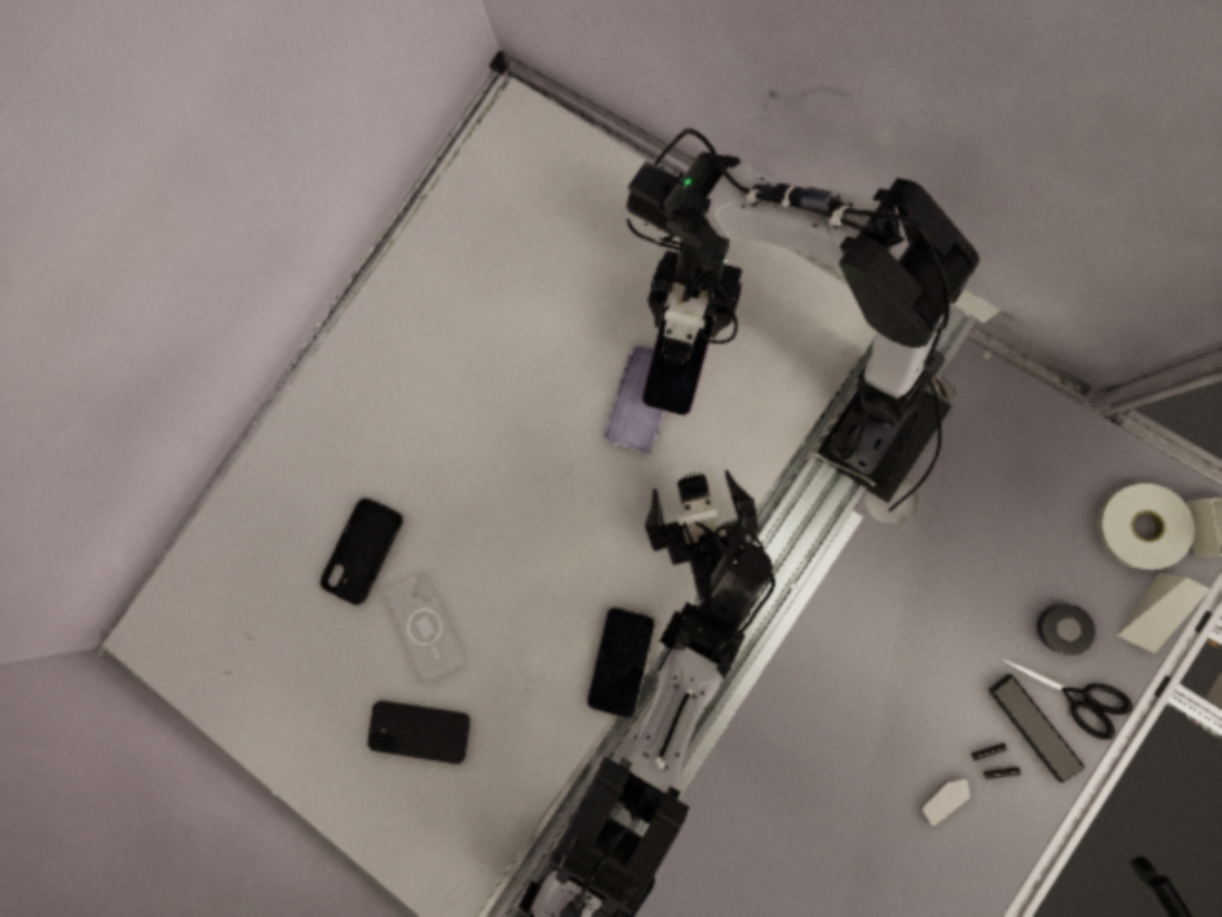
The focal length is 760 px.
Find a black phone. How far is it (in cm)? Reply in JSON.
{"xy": [451, 734], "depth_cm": 109.0}
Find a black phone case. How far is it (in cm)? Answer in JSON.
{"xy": [363, 547], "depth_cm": 114.0}
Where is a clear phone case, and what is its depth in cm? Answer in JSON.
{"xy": [415, 614], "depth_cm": 112.1}
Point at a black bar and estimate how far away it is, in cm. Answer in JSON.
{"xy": [1020, 705], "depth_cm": 99.5}
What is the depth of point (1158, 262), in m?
0.78
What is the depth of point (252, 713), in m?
1.13
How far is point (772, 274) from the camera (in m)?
1.12
